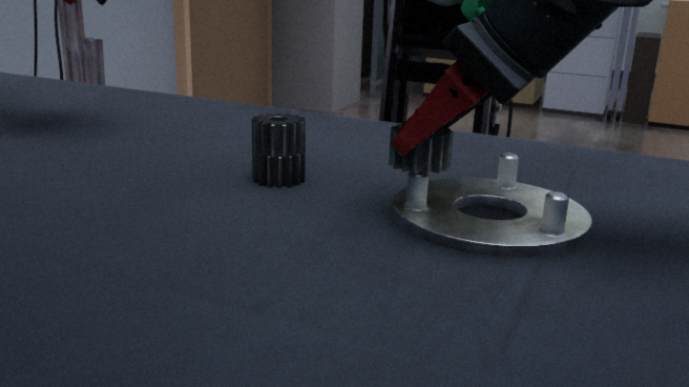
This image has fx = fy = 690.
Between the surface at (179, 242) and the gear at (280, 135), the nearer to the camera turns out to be the surface at (179, 242).
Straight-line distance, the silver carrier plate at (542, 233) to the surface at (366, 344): 6.9 inches.
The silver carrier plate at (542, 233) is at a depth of 17.7 inches.
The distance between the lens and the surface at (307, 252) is 16.8 inches.
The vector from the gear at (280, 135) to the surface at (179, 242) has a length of 5.3 inches.
